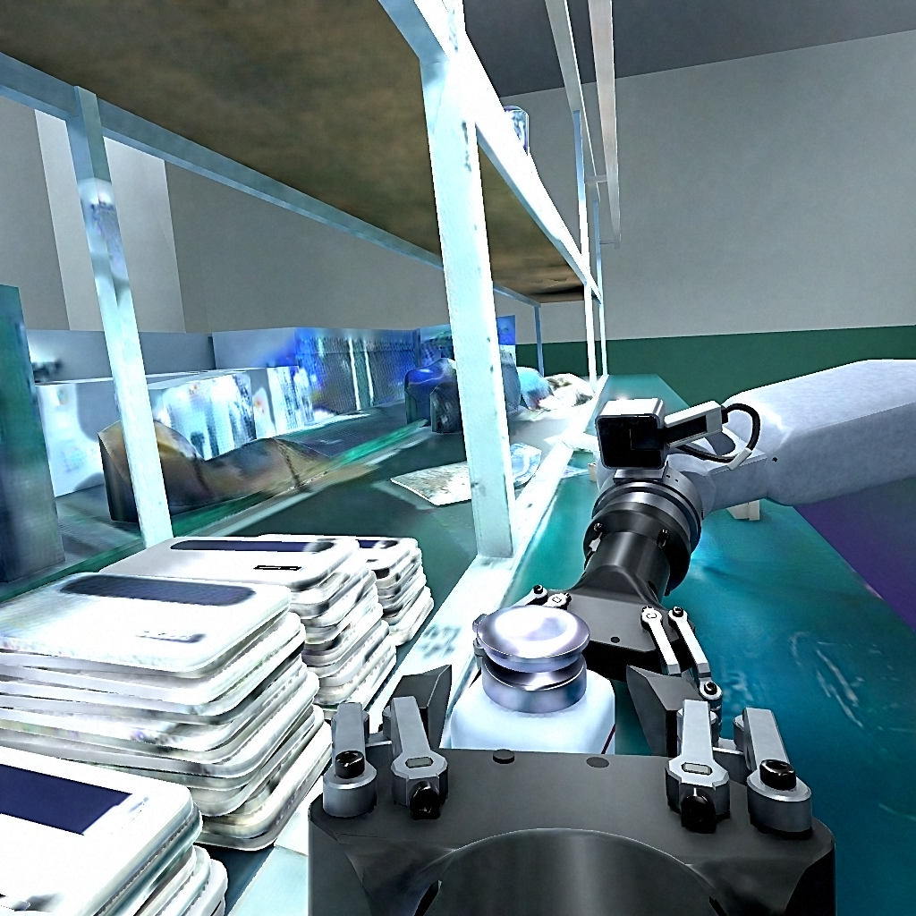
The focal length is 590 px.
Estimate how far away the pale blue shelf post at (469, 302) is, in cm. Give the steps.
Physical size ≈ 47.3 cm
Edge pixels: (444, 61), (496, 557)
Size in the image = √((496 − 444)² + (557 − 61)²) = 499 px
Depth = focal length × physical size ÷ size in the image = 590 × 47.3 ÷ 499 = 55.9 cm
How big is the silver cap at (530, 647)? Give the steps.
Physical size ≈ 4.3 cm
Edge pixels: (530, 604), (530, 713)
Size in the image = 713 − 604 = 109 px
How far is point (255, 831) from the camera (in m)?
0.269
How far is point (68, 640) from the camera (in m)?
0.275
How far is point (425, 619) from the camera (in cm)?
50.1
